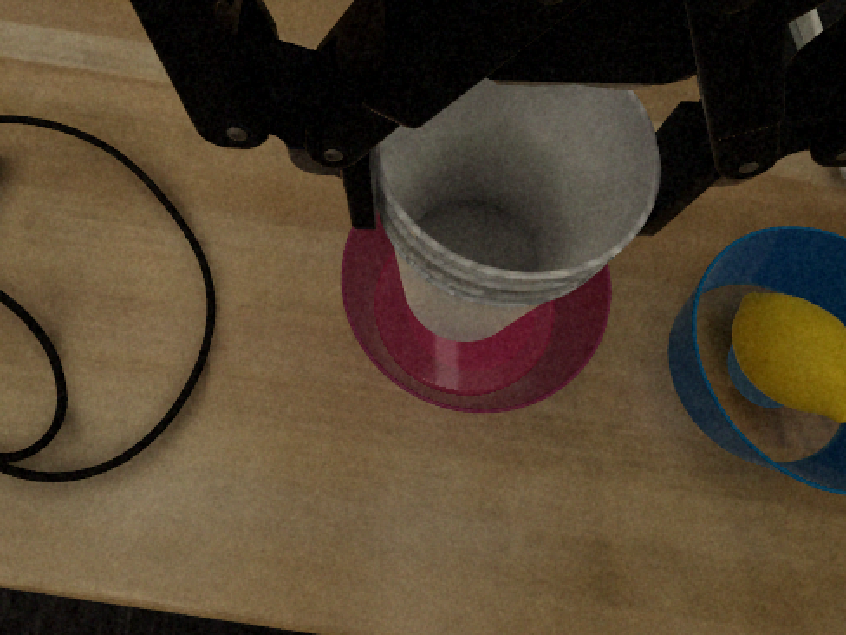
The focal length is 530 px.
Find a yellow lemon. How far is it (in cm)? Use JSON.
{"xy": [805, 368], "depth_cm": 23.0}
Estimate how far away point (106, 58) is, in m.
0.317
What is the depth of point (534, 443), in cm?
25.5
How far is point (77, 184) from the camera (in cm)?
28.7
